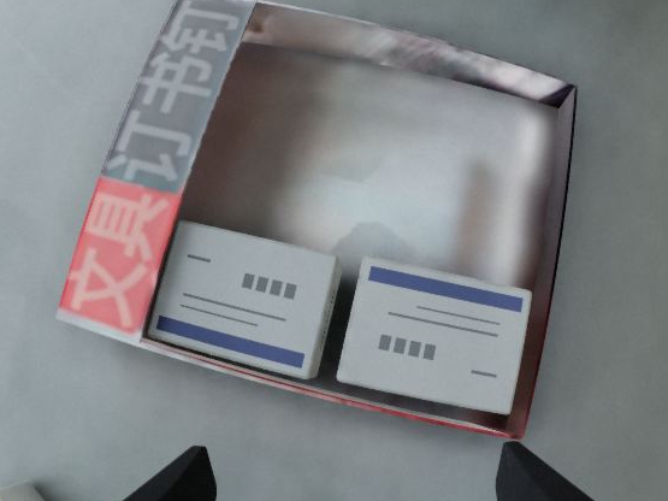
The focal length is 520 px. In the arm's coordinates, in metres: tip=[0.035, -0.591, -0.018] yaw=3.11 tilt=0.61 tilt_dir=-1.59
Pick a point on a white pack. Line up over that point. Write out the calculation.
White pack: at (406, 332)
Spot straight below the gripper: (359, 428)
Error right in the picture ≈ 0.015 m
Error up in the picture ≈ 0.031 m
Picture right, in the arm's axes = (cos(yaw), sin(yaw)) = (cos(3.11), sin(3.11)) = (-1.000, 0.032)
Picture up, in the arm's axes = (-sin(yaw), cos(yaw)) = (-0.032, -1.000)
Move = error right × picture right + error up × picture up = 0.015 × (-1.000, 0.032) + 0.031 × (-0.032, -1.000) = (-0.016, -0.031) m
Target = tip + move = (0.035, -0.591) + (-0.016, -0.031) = (0.019, -0.622) m
Length of the move = √((-0.016)² + (-0.031)²) = 0.035 m
Lined up already (within 0.02 m)? 0.035 ≥ 0.02, so no
